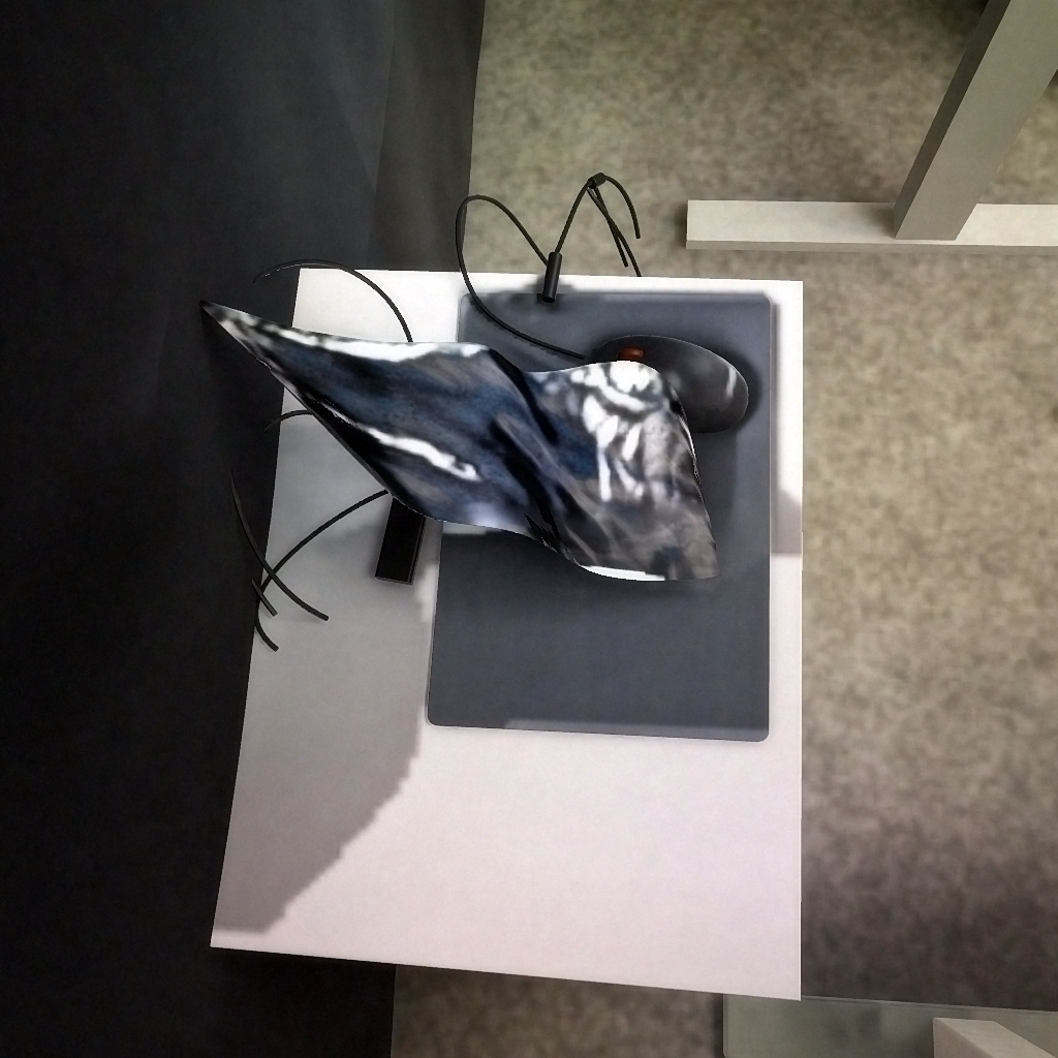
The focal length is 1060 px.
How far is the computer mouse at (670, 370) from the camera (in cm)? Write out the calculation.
Physical size ≈ 10.1 cm
Edge pixels: (621, 336), (741, 419)
Size in pixels = sqrt((741 - 621)^2 + (419 - 336)^2) = 146 px
Depth = focal length * physical size / size in pixels = 1060 * 10.1 / 146 = 73.3 cm
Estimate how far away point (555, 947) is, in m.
0.666
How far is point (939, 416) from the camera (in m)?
1.400
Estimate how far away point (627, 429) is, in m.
0.697
